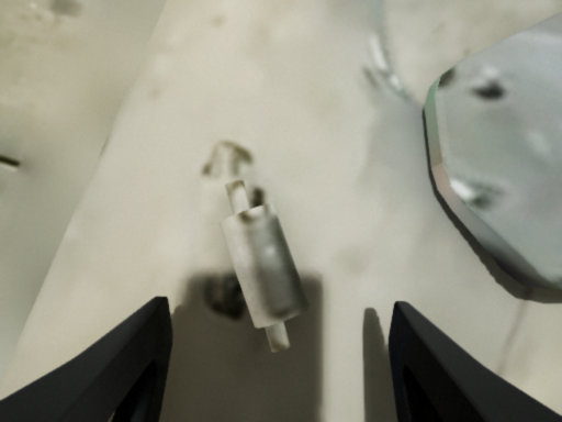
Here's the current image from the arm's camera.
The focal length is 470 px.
**depth from camera for the point at column 546, row 274
Answer in centimeters. Roughly is fine. Return JSON.**
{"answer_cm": 12}

**what depth is the small cylinder @ column 262, row 251 at
Answer in centimeters. Roughly is fine. Return JSON.**
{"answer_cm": 13}

**Give me the depth of the point at column 4, row 420. Answer in centimeters. Roughly is fine. Return JSON.**
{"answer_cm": 6}

**closer to camera: the point at column 400, row 325 or the point at column 271, row 323? Return JSON.**
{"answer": "point at column 400, row 325"}

